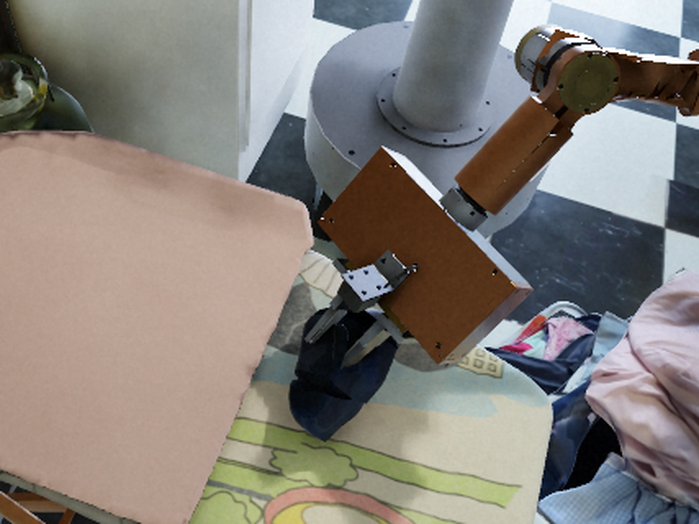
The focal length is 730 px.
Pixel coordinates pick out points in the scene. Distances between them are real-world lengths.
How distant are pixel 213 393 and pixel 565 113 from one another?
37.9 cm

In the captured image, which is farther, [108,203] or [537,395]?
[108,203]

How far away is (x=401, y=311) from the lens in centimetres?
55.8

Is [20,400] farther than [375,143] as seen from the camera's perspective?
No

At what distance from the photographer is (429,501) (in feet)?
2.066

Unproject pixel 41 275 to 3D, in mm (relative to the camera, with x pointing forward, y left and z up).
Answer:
(704, 300, -14)

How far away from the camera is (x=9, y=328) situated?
0.668 metres

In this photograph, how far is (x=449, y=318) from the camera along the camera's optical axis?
21.23 inches

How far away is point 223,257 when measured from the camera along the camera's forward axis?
2.440ft

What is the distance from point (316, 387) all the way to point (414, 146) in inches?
37.26

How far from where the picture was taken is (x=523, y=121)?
1.718ft

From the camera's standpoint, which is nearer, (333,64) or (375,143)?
(375,143)

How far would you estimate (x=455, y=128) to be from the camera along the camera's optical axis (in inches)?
58.90

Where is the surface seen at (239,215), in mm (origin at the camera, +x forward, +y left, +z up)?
(778, 117, 50)

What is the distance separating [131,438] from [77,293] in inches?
6.31

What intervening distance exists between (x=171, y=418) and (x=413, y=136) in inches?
38.19

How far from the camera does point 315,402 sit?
1.958ft

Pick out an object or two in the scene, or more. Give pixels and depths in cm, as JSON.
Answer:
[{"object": "pink cloth", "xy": [99, 280], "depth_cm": 70.9}]
